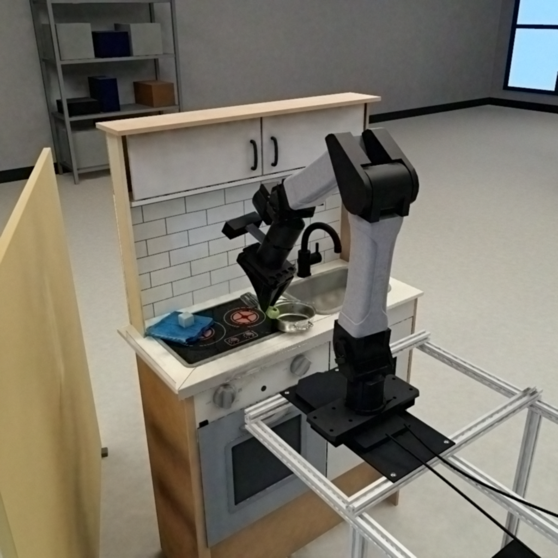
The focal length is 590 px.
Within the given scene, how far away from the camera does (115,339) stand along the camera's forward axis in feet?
8.456

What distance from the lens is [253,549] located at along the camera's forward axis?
57.16 inches

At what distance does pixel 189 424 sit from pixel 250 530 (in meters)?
0.452

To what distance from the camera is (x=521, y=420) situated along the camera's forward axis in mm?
2047

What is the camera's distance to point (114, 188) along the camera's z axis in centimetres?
115.9

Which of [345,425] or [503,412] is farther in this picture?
[503,412]

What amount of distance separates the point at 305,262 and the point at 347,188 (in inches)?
26.51

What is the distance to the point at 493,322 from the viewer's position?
105.46 inches

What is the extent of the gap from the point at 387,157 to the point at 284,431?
2.297 feet

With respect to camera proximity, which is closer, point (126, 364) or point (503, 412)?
point (503, 412)

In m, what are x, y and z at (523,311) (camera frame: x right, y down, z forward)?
(1.140, 0.151, 2.770)

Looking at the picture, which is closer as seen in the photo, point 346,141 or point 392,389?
point 346,141

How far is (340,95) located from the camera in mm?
1399

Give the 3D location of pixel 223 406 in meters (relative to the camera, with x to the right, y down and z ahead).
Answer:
(-0.107, 0.245, 1.144)

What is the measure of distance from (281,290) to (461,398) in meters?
1.254

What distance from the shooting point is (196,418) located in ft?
3.710

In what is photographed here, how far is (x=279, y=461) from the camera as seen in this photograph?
1.321m
